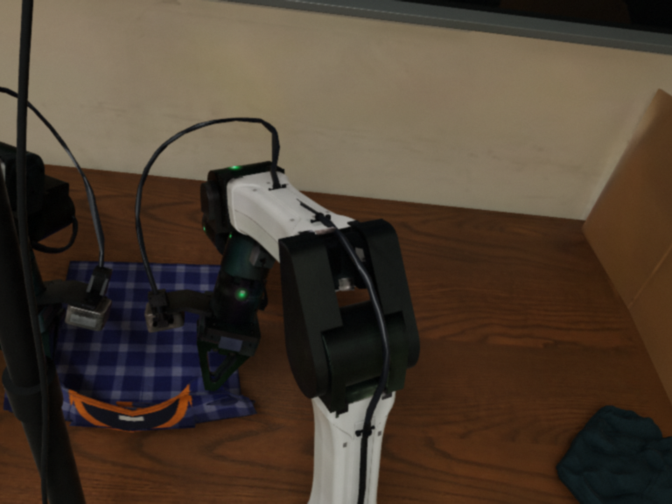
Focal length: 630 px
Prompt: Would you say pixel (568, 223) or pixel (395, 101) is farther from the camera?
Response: Pixel (568, 223).

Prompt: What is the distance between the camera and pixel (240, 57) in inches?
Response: 41.8 in.

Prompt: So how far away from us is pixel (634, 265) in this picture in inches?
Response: 45.7 in.

